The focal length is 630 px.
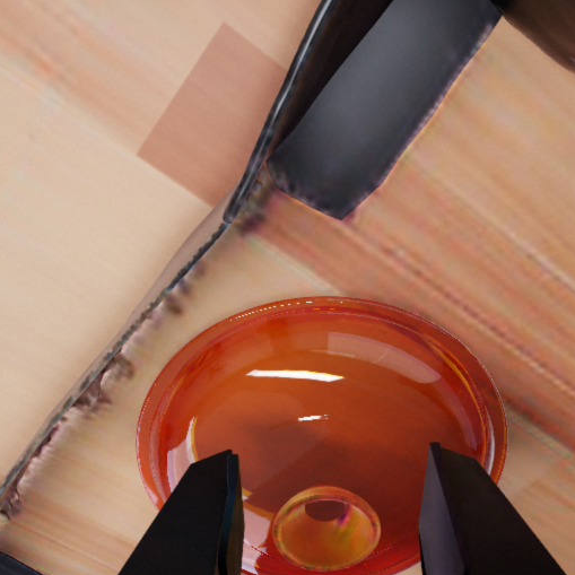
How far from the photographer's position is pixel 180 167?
0.390ft

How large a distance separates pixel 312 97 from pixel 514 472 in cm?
10.4

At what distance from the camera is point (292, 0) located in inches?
4.15

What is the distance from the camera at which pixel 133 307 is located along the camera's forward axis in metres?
0.133

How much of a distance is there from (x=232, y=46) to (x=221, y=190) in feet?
0.085

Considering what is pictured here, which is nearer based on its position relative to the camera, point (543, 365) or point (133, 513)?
point (543, 365)

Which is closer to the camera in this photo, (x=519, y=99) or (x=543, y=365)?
(x=519, y=99)

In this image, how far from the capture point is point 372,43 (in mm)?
108

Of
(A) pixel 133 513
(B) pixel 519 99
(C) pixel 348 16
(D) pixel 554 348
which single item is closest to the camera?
(C) pixel 348 16

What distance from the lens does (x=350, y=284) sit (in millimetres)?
130

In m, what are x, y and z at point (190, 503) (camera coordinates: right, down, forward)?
(-0.018, 0.039, 0.114)

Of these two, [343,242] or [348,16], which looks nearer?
[348,16]

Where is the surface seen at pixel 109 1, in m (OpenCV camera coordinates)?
(-0.030, -0.048, 0.106)

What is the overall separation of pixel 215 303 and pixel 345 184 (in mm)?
37

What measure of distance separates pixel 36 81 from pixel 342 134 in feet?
0.181

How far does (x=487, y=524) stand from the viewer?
0.358 ft

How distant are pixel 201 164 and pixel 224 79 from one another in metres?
0.016

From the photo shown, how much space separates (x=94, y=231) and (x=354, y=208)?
0.168 feet

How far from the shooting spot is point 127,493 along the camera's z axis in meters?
0.157

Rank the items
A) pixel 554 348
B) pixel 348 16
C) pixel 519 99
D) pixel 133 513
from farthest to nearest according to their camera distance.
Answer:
1. pixel 133 513
2. pixel 554 348
3. pixel 519 99
4. pixel 348 16

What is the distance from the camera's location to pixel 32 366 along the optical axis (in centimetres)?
14.0

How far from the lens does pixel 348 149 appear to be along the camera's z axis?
0.383 ft

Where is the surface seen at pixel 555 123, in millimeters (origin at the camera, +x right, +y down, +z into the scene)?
(49, -30, 115)
